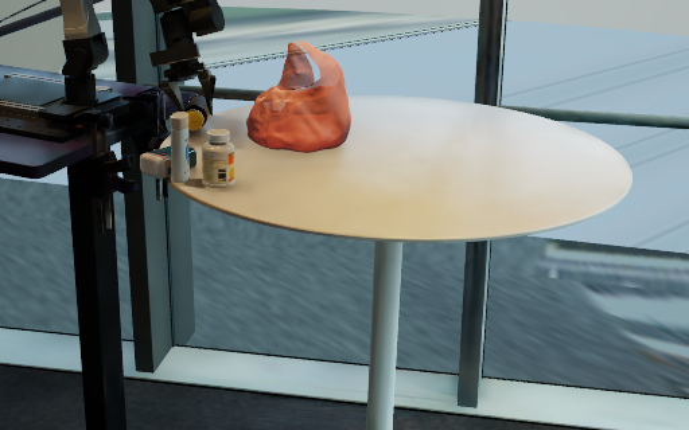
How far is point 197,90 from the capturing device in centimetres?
306.4

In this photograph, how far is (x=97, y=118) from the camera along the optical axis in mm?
2133

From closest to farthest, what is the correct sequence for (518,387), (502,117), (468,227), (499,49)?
(468,227), (502,117), (499,49), (518,387)

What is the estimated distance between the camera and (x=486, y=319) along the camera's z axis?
3.295m

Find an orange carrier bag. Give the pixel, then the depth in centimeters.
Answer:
(296, 122), 206.3 centimeters

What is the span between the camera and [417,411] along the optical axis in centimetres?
321.3

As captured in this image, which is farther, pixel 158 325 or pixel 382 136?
pixel 158 325

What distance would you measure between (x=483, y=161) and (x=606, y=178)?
23.0cm

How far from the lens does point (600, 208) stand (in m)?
1.858

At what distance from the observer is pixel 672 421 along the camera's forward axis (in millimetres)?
3162

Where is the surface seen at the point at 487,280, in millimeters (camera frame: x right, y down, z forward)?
(424, 193, 3243)

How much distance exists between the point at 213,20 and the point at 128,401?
1.527 metres

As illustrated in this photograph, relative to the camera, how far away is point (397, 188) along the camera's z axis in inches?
75.77

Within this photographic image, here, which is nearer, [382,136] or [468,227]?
[468,227]

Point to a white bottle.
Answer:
(178, 167)

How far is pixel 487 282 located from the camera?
3251 millimetres

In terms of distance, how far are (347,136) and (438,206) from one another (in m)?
0.433

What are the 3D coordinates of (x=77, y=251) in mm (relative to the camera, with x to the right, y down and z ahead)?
(-581, 80, 2381)

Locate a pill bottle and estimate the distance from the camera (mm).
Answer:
[213, 164], 1877 mm

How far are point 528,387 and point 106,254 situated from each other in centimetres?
148.7
